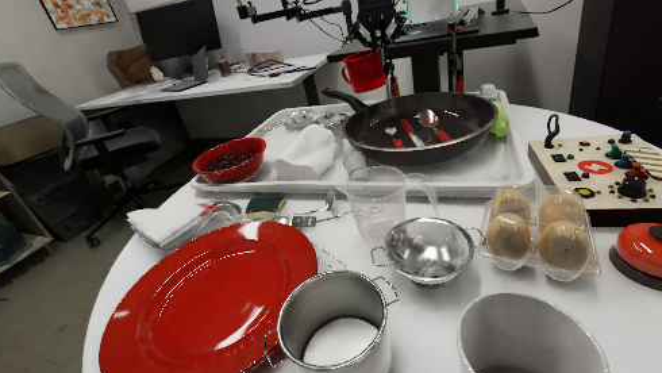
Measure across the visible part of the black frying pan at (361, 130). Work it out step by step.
Physical size ~ 29.3 cm
Edge pixels: (341, 127), (488, 131)
Apparent size = sqrt((488 - 341)**2 + (131 - 127)**2) = 147 px
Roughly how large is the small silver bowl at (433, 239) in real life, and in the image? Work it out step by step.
Physical size ~ 9.9 cm
Edge pixels: (390, 229), (467, 266)
Apparent size = sqrt((467 - 390)**2 + (266 - 229)**2) = 85 px
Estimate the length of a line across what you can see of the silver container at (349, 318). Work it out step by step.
Physical size ~ 10.3 cm
Edge pixels: (274, 329), (390, 346)
Apparent size = sqrt((390 - 274)**2 + (346 - 329)**2) = 117 px
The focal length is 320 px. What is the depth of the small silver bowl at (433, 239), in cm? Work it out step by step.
Depth = focal length * physical size / apparent size = 320 * 9.9 / 85 = 37.3 cm
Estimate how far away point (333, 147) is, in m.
0.678
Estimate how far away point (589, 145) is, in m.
0.496
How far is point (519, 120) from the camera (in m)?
0.685
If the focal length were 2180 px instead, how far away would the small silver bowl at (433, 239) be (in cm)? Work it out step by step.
Depth = focal length * physical size / apparent size = 2180 * 9.9 / 85 = 253.9 cm
